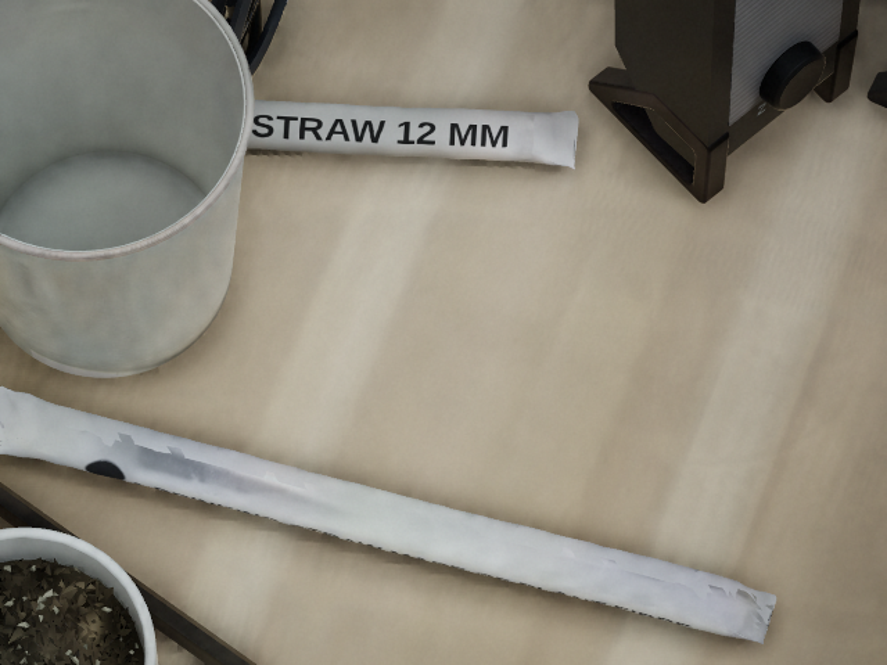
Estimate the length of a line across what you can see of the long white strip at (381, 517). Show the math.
Physical size ≈ 1.8 cm
Edge pixels: (374, 547), (388, 491)
Size in pixels = √((388 − 374)² + (547 − 491)²) = 58 px
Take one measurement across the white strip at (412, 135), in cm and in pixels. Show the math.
Physical size ≈ 1.6 cm
Edge pixels: (411, 156), (414, 108)
Size in pixels = √((414 − 411)² + (156 − 108)²) = 48 px
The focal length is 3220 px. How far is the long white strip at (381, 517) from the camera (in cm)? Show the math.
Distance = focal length × physical size ÷ size in pixels = 3220 × 1.8 ÷ 58 = 99.9 cm
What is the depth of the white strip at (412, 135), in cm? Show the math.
Distance = focal length × physical size ÷ size in pixels = 3220 × 1.6 ÷ 48 = 107.3 cm
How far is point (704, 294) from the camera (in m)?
1.054
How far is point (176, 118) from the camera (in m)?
1.028
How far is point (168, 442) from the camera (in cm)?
100.8
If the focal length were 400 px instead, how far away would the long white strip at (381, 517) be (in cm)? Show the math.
Distance = focal length × physical size ÷ size in pixels = 400 × 1.8 ÷ 58 = 12.4 cm
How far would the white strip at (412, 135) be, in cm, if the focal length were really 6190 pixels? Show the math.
Distance = focal length × physical size ÷ size in pixels = 6190 × 1.6 ÷ 48 = 206.3 cm
